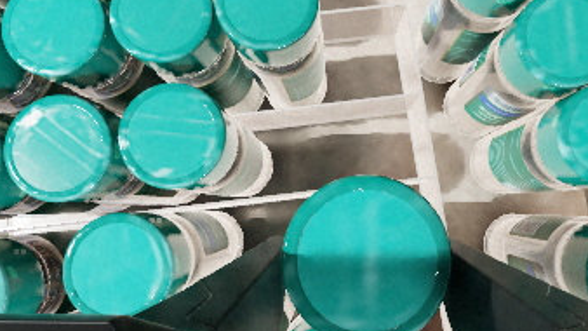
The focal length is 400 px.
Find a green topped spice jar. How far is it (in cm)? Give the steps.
Position in the image: (360, 274)
Endpoints: (282, 261), (452, 261)
Apparent size = 452 - 282 = 170 px
Physical size ≈ 4.1 cm
Depth = focal length * physical size / apparent size = 400 * 4.1 / 170 = 9.6 cm
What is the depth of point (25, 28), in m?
0.157
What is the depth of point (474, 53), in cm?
22.1
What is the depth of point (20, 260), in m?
0.157
